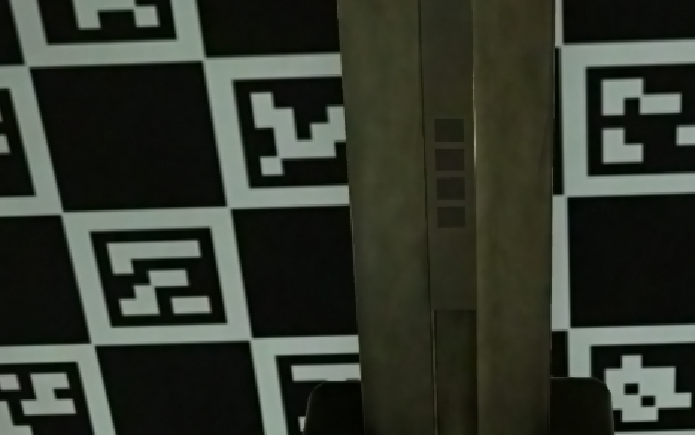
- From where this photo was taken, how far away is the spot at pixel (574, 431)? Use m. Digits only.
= 0.129
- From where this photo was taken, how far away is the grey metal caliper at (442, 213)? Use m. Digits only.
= 0.118
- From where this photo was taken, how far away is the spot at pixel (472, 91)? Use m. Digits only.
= 0.112
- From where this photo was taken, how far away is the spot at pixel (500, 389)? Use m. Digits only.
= 0.126
